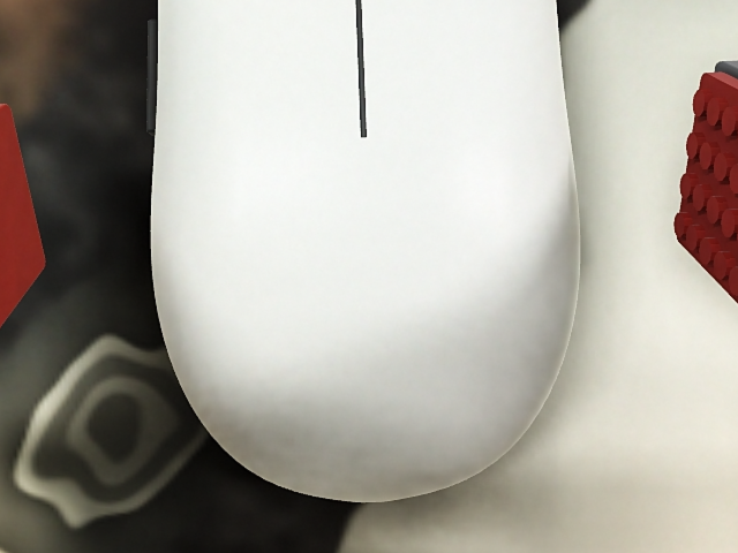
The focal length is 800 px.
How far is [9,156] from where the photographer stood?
0.092 meters

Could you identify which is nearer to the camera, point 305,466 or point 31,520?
point 305,466

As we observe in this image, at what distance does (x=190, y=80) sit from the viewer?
0.093m

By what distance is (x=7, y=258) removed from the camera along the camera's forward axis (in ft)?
0.295

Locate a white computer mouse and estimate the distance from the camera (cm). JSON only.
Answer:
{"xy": [406, 247], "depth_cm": 8.9}

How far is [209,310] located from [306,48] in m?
0.032

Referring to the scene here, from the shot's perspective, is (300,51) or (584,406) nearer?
(300,51)

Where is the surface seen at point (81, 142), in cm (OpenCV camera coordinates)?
(-4.4, -2.1, 12.2)

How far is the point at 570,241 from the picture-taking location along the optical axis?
9.7cm

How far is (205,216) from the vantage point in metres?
0.091

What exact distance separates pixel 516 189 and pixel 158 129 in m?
0.045

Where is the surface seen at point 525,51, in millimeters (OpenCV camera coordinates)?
(18, -26, 94)

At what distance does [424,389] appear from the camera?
94 millimetres

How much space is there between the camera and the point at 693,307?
0.125 m

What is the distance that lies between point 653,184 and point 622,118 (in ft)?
0.037

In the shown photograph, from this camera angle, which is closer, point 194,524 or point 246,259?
point 246,259

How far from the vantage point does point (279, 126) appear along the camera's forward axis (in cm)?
8.9

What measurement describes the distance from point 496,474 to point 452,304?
46 millimetres
